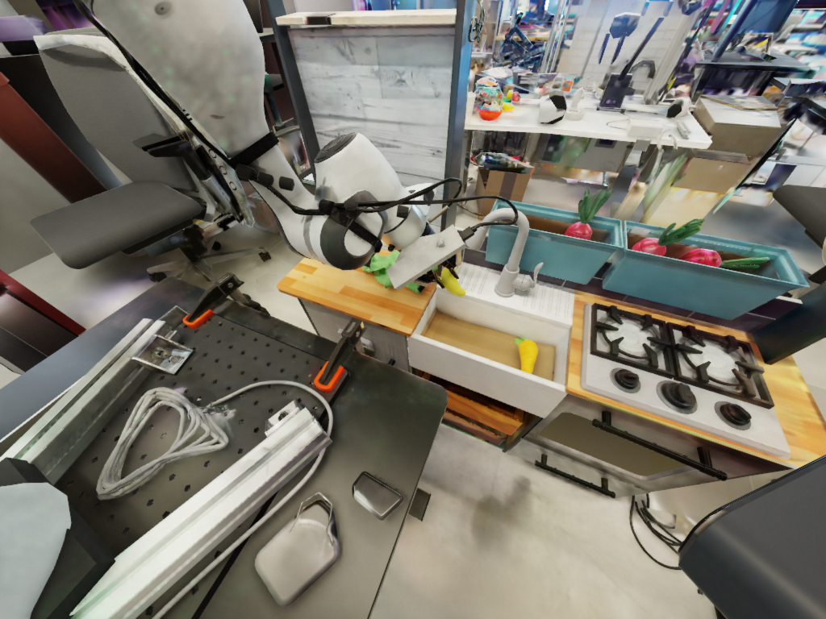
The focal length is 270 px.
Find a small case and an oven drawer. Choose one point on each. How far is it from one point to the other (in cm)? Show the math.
Small case: at (296, 574), depth ≈ 24.8 cm
Oven drawer: at (598, 477), depth ≈ 76.1 cm
Difference in the image plane ≈ 67.9 cm
Depth difference = 76.1 - 24.8 = 51.3 cm
Straight-line distance = √(difference in the image plane² + depth difference²) = √(67.9² + 51.3²) = 85.1 cm
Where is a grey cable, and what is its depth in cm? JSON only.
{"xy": [179, 595], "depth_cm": 23.6}
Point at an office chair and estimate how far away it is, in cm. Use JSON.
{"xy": [165, 172], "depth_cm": 115.8}
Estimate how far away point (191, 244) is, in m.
1.291
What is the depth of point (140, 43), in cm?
20.9
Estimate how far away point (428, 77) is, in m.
0.451
